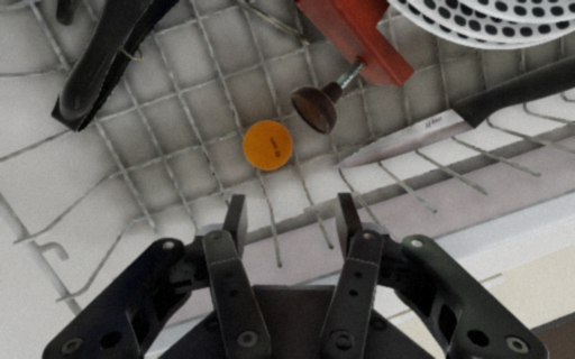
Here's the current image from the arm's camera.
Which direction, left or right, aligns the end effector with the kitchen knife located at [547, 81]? Right for the kitchen knife located at [547, 81].
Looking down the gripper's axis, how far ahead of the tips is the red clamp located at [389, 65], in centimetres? 5.7 cm from the fingertips.
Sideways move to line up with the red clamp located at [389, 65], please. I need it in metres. Around 0.062 m to the right.
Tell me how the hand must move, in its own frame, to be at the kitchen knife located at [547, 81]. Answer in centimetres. The gripper should go 21.0 cm to the right, 5.1 cm up and 11.6 cm forward.
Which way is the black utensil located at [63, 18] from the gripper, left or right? Pretty sure it's left.
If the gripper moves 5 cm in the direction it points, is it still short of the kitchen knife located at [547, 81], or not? yes
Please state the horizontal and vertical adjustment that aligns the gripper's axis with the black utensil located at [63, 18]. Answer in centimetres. To center the black utensil located at [63, 18] on the tool axis, the gripper moves 15.9 cm to the left and 9.7 cm up.
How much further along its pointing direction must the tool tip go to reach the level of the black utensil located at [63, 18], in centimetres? Approximately 9.4 cm.
